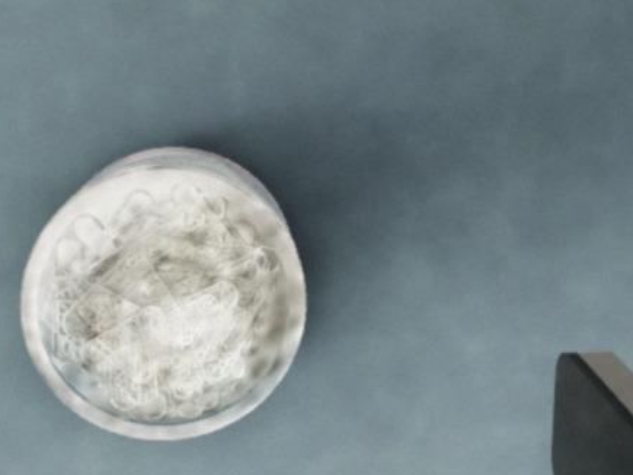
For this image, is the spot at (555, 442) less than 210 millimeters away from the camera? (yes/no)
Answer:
yes
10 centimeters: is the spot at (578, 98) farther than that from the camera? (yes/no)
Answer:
yes
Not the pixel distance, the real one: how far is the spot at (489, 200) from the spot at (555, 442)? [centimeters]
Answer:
It comes to 10.6 centimeters.
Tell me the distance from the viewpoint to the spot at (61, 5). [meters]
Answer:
Looks like 0.229 meters.
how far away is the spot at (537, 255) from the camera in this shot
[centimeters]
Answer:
25.2 centimeters or so.
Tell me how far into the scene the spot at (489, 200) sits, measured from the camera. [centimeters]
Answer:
It's roughly 24.7 centimeters from the lens.
